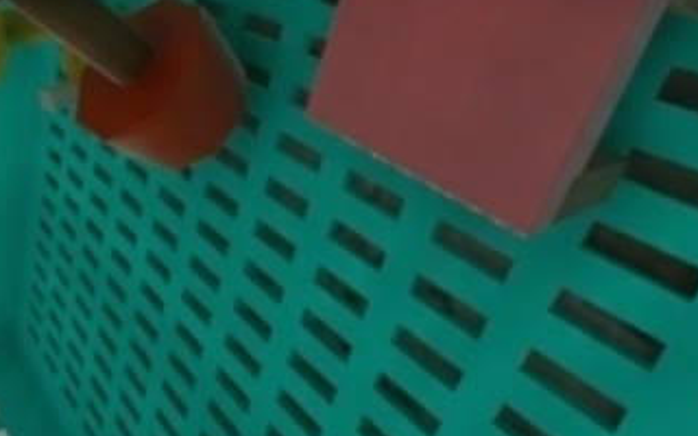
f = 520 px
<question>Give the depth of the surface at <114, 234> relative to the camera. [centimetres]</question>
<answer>12.8 centimetres</answer>
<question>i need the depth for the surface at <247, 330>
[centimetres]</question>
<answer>10.0 centimetres</answer>
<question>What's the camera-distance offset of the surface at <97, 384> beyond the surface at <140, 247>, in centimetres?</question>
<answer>2.7 centimetres</answer>
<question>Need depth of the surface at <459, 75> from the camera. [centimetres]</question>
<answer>4.2 centimetres</answer>
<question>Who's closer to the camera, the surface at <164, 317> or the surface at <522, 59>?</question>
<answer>The surface at <522, 59></answer>
